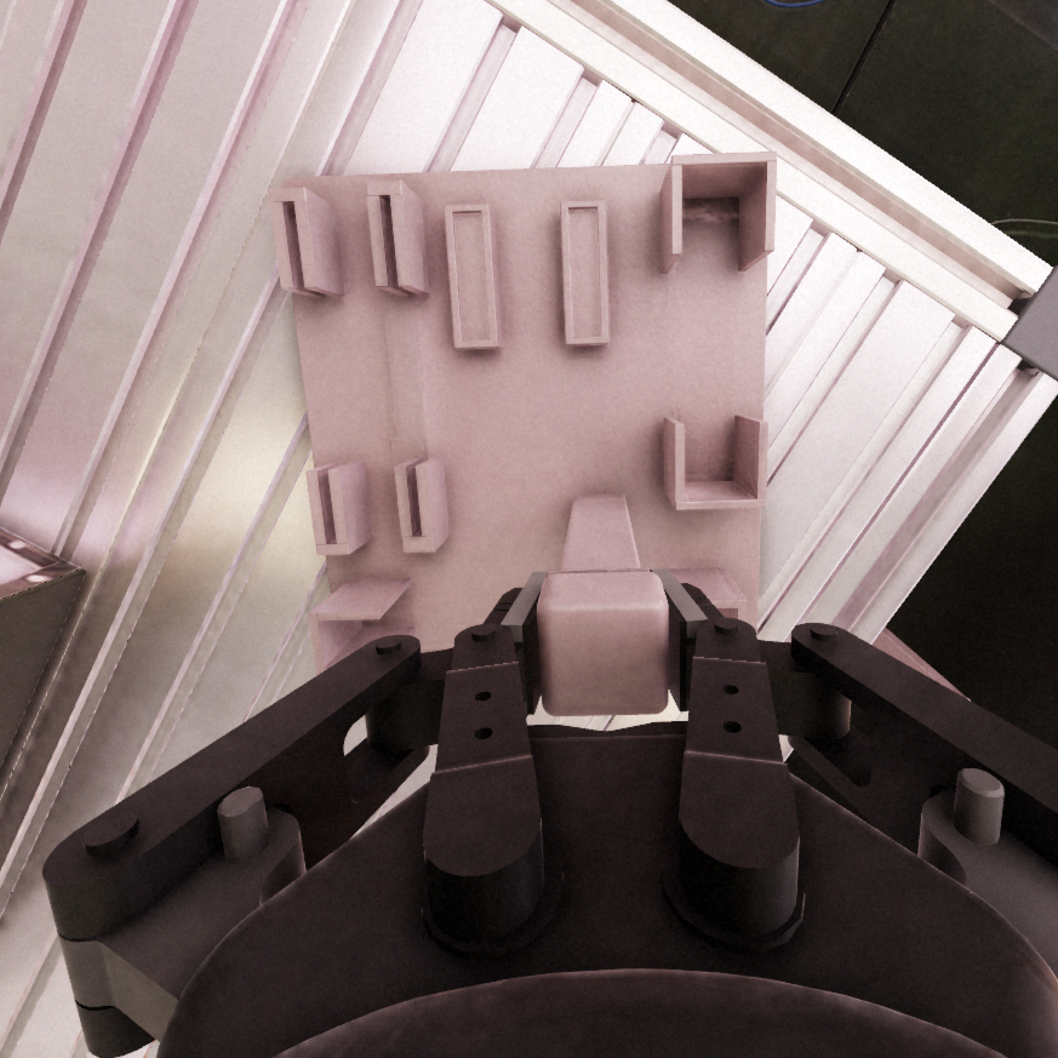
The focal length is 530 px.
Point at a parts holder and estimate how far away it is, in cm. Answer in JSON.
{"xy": [611, 424], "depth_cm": 24.6}
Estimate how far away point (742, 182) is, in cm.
21.1
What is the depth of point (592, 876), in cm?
5.8
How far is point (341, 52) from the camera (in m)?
0.228
